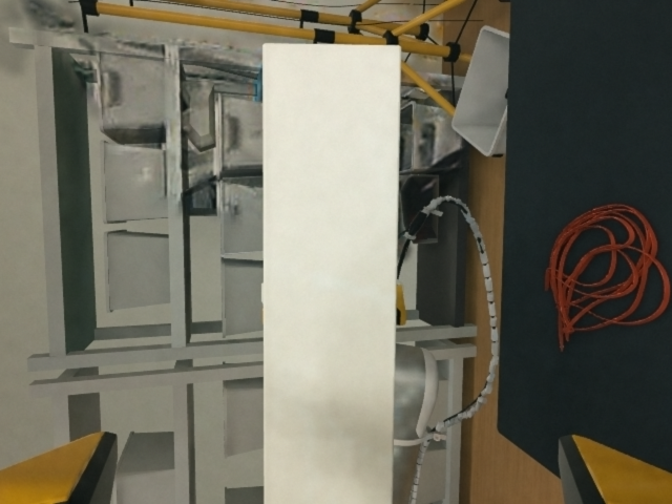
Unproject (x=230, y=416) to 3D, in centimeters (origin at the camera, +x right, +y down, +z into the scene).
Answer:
(-44.1, 68.6, 174.8)

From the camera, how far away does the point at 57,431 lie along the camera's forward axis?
5.113 feet

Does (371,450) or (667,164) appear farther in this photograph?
(667,164)

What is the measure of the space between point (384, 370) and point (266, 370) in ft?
0.178

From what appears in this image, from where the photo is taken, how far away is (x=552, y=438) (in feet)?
1.918

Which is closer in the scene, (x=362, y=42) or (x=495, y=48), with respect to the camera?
(x=495, y=48)

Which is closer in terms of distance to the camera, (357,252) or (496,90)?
(357,252)

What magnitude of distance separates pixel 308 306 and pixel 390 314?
0.123ft

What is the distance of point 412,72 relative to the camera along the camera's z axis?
5.608 ft

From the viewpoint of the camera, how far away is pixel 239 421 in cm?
176.4

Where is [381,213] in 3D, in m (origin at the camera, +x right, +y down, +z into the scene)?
(0.020, -0.017, 0.187)

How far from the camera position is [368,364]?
192 millimetres

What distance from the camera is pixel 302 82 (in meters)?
0.182

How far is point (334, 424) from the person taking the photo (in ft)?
0.635

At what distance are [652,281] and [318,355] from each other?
430 millimetres

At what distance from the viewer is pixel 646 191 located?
0.451 metres

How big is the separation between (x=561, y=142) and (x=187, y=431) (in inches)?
66.22
